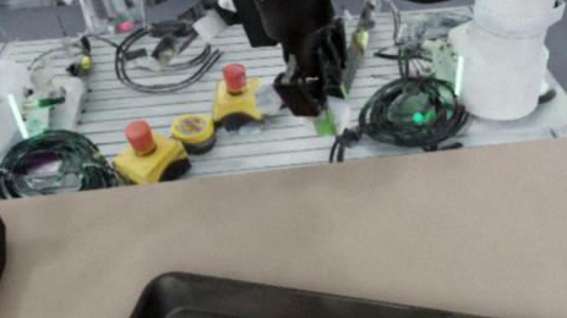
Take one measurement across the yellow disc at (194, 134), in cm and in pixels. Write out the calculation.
Physical span ~ 6.6 cm
Edges: (171, 134), (215, 134)
Apparent span = 215 - 171 = 44 px
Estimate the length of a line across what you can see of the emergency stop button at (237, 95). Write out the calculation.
Physical span ~ 11.5 cm
Edges: (235, 63), (241, 134)
Apparent span = sqrt((241 - 235)**2 + (134 - 63)**2) = 71 px
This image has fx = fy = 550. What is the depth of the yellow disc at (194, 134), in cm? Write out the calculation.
Depth = focal length * physical span / apparent span = 550 * 6.6 / 44 = 82.5 cm
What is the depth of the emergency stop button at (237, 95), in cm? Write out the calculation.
Depth = focal length * physical span / apparent span = 550 * 11.5 / 71 = 89.1 cm
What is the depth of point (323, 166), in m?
0.650
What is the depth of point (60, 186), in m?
0.826
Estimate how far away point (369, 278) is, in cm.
53.2
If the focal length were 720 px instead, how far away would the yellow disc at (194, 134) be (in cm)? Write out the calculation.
Depth = focal length * physical span / apparent span = 720 * 6.6 / 44 = 108.0 cm
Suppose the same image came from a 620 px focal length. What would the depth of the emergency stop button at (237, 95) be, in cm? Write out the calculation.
Depth = focal length * physical span / apparent span = 620 * 11.5 / 71 = 100.4 cm
